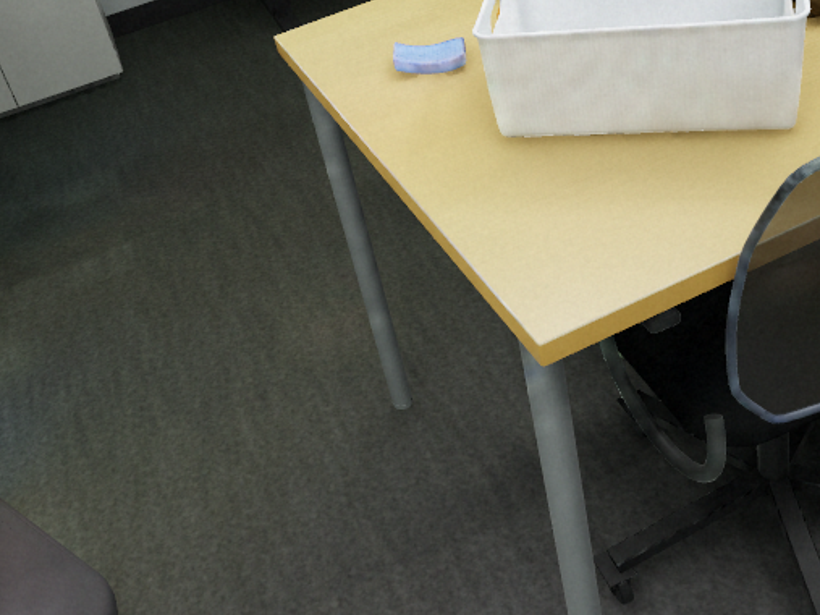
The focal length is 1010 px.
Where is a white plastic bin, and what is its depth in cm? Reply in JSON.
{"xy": [710, 63], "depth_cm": 116.0}
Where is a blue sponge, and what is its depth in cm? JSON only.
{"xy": [429, 57], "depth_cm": 151.5}
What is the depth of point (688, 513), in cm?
165.5
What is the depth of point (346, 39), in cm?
167.1
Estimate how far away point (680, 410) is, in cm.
134.1
